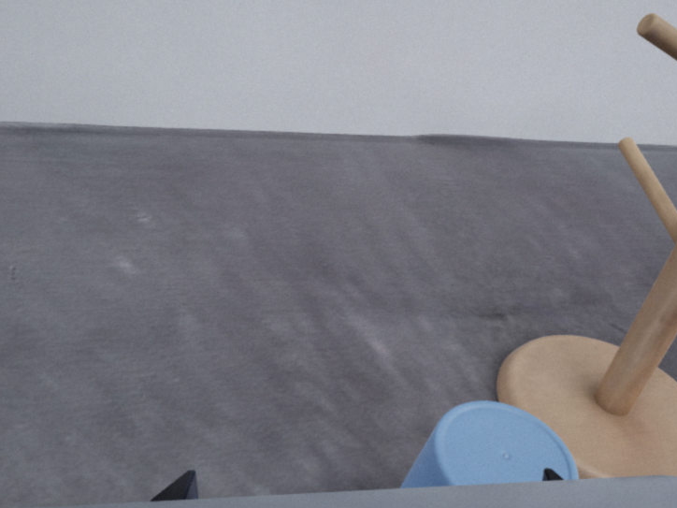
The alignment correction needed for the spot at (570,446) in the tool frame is 0.125 metres to the right and 0.122 metres down.
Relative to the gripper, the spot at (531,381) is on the right.
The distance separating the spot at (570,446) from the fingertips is 0.247 metres.
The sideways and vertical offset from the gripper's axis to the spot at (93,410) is 0.154 metres to the left and 0.089 metres down.
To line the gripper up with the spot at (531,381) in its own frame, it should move 0.114 metres to the right and 0.108 metres down.
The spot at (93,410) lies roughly 0.243 metres from the fingertips.
